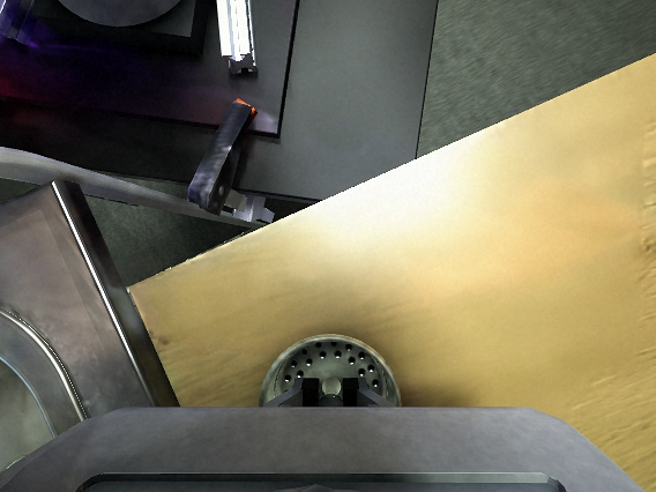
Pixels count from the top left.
Operator: Tell me how far into the scene the surface at [1, 491] sits, measured from the camera.
A) 3.1 inches
B) 6.0 inches
Robot: A)
Operator: Pick the nearer of the surface at [271, 44] and the surface at [596, 29].
A) the surface at [271, 44]
B) the surface at [596, 29]
Robot: A)
Operator: Could you estimate how far the surface at [265, 110] is from the camera?
A) 10.5 inches
B) 19.8 inches
Robot: A)
Operator: Find the distance between the surface at [159, 483] and the camera.
A) 5.6 inches
B) 3.5 inches
Robot: B)
Operator: Need depth of the surface at [252, 165] from the camera.
A) 11.0 inches
B) 6.0 inches
Robot: A)
